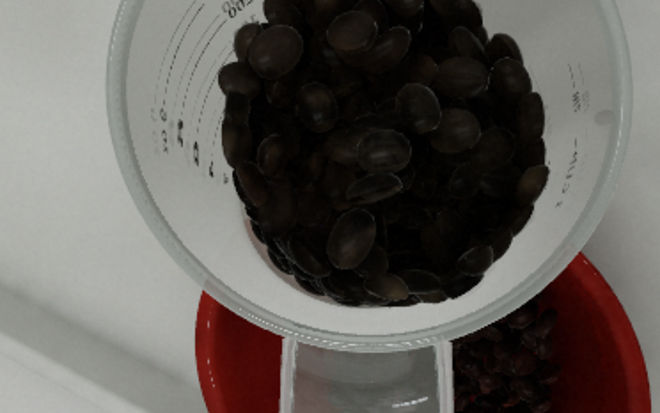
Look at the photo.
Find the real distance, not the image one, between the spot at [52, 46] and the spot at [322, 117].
24.6 cm
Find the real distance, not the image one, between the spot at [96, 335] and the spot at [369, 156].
28.6 cm
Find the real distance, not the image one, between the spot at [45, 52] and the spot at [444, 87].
26.2 cm
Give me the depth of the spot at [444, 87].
16.4 cm
